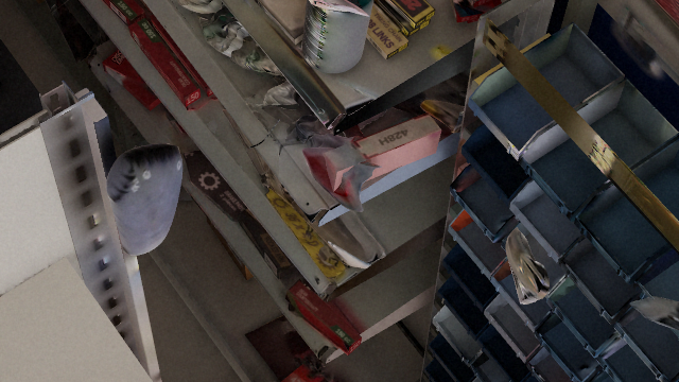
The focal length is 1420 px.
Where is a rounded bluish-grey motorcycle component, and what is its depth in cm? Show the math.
Location: (149, 221)
Edges: (109, 199), (177, 199)
Span in pixels = 177 - 109 = 68 px
Physical span ≈ 7.4 cm
Distance from the camera = focal length · physical span / span in pixels = 1420 · 7.4 / 68 = 154.5 cm
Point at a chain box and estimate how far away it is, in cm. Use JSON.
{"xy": [396, 18], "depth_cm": 198.6}
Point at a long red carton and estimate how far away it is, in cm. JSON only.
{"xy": [179, 76], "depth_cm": 260.1}
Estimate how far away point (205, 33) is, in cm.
232.6
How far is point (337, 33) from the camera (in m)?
1.871
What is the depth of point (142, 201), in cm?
149.6
